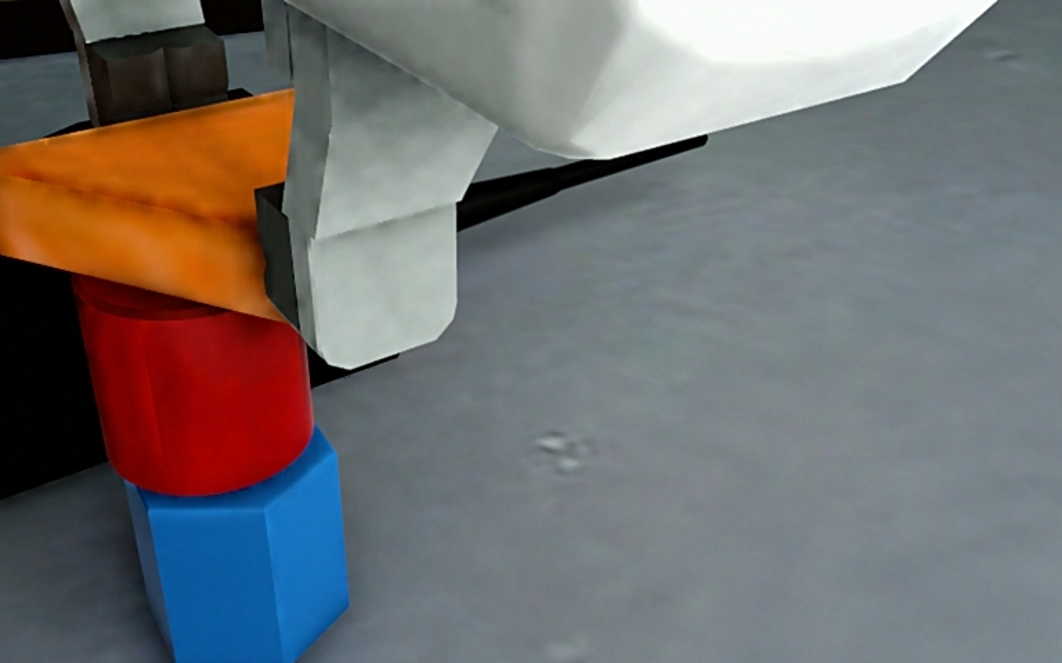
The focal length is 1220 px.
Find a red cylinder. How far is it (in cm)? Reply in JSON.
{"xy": [231, 381], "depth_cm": 16.6}
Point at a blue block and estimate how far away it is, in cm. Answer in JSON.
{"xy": [264, 547], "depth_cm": 17.6}
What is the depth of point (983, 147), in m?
0.377
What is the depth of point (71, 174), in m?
0.161
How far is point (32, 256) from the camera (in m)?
0.168
